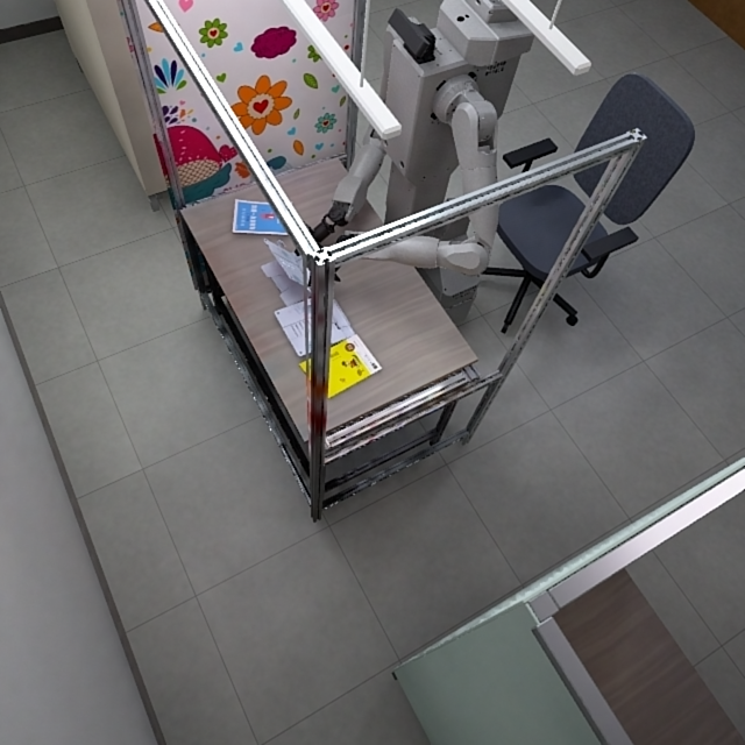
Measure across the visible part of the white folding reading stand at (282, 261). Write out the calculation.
Physical span: about 22.3 cm
Opposite edges: (282, 241), (282, 299)
Span in the image = 299 - 241 = 58 px
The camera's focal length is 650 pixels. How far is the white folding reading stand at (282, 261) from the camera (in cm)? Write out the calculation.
Distance = focal length * physical span / span in the image = 650 * 22.3 / 58 = 249.9 cm
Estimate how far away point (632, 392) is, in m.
3.20
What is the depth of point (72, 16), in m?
3.07
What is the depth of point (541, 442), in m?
3.03
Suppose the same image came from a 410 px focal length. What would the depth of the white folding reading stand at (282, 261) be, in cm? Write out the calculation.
Distance = focal length * physical span / span in the image = 410 * 22.3 / 58 = 157.6 cm
